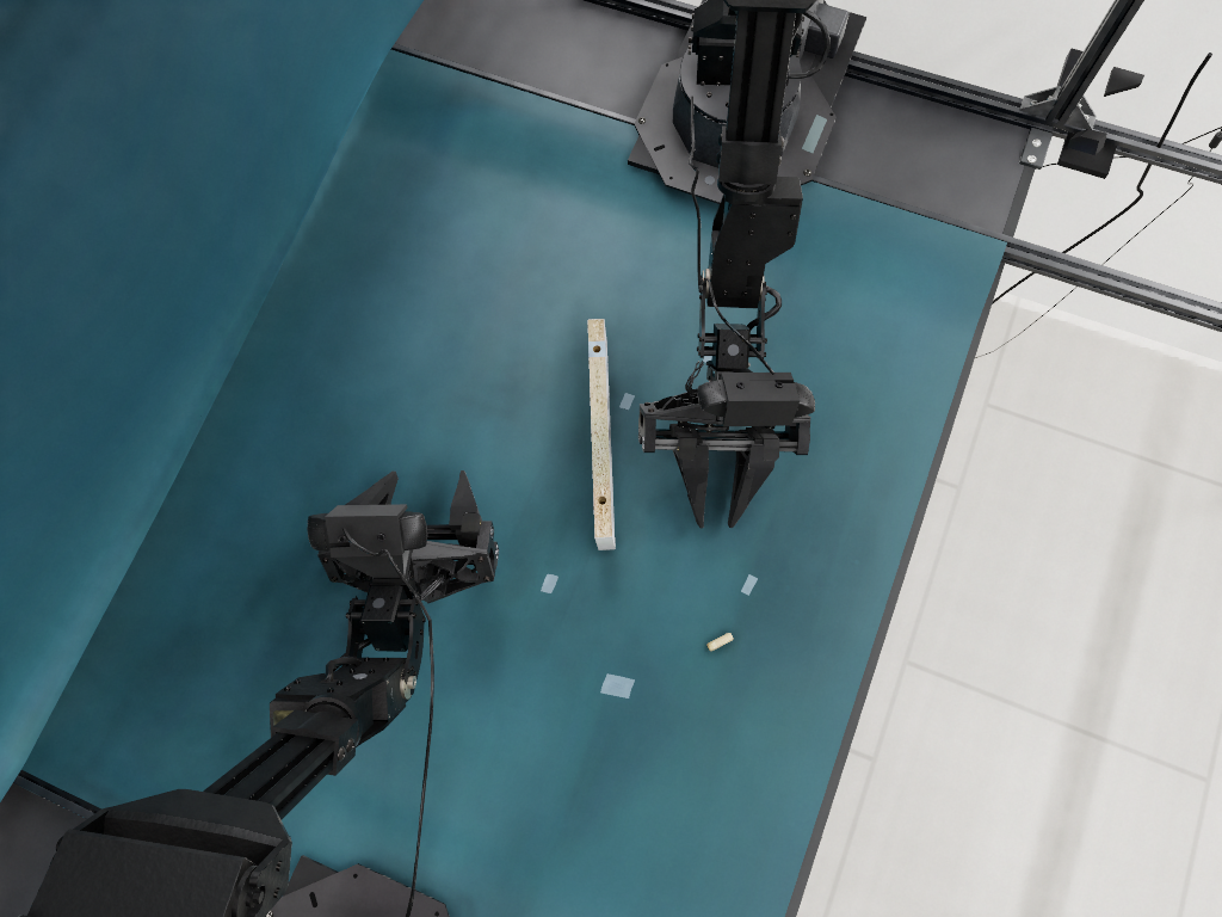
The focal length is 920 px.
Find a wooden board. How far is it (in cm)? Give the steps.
Pixel: (600, 413)
Edge pixels: (596, 318), (605, 550)
Size in pixels = √((605 - 596)² + (550 - 318)²) = 232 px
Actual size ≈ 22.8 cm
Distance from the camera = focal length · actual size / size in pixels = 920 · 22.8 / 232 = 90.4 cm
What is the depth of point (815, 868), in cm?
146.8
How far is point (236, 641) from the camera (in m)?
0.885
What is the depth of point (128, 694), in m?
0.873
